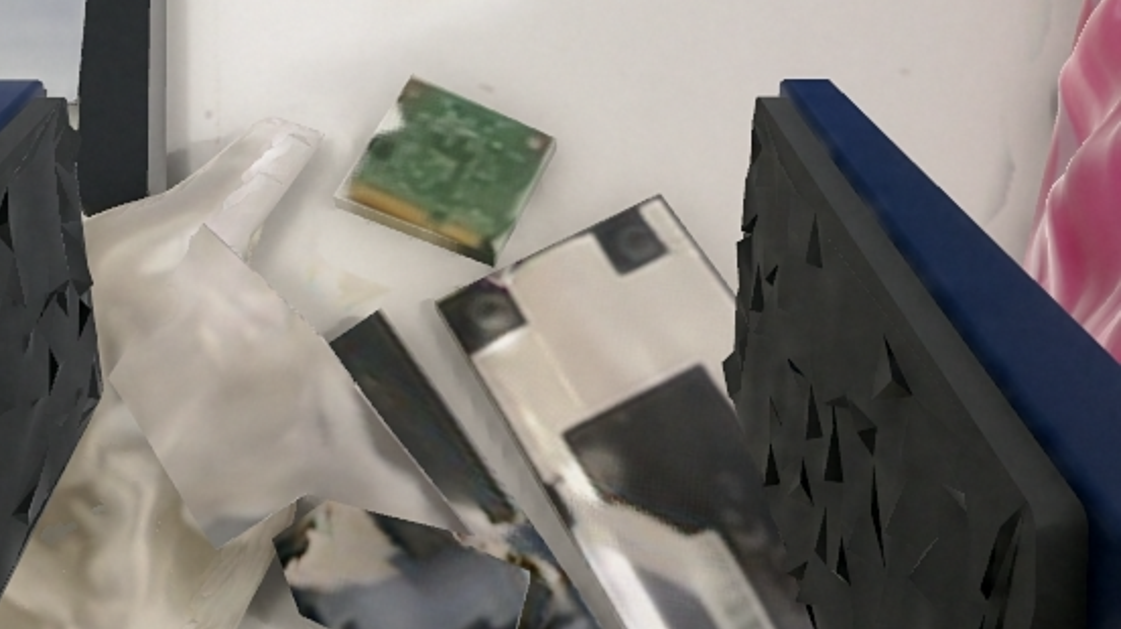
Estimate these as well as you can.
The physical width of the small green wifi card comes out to 2.9 centimeters.
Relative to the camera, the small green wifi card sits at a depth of 20.9 centimeters.
